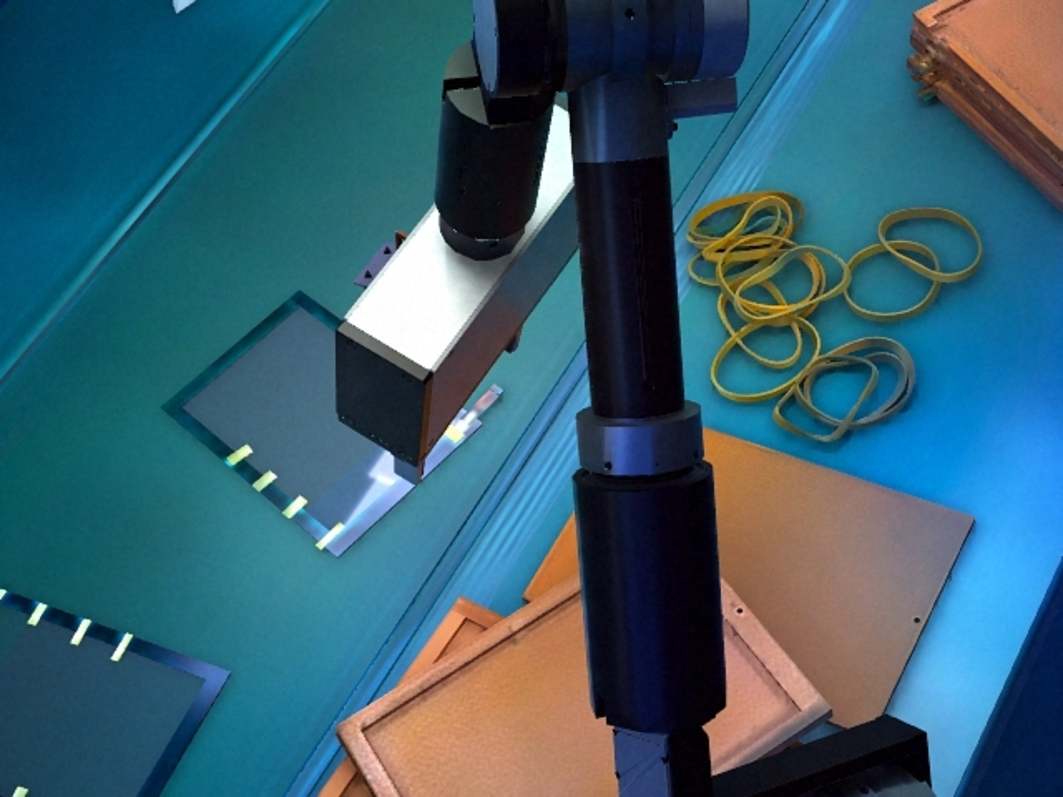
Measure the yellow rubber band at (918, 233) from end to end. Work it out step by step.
Real span: about 8.0 cm
Opposite edges: (885, 217), (979, 264)
Apparent span = sqrt((979 - 885)^2 + (264 - 217)^2) = 105 px
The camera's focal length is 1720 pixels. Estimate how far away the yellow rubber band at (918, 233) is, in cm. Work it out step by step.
Depth = focal length * real span / apparent span = 1720 * 8.0 / 105 = 131.0 cm
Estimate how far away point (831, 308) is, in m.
1.238
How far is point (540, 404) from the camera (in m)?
1.245
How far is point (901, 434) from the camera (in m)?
1.161
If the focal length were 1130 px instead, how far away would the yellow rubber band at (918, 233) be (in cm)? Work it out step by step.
Depth = focal length * real span / apparent span = 1130 * 8.0 / 105 = 86.1 cm
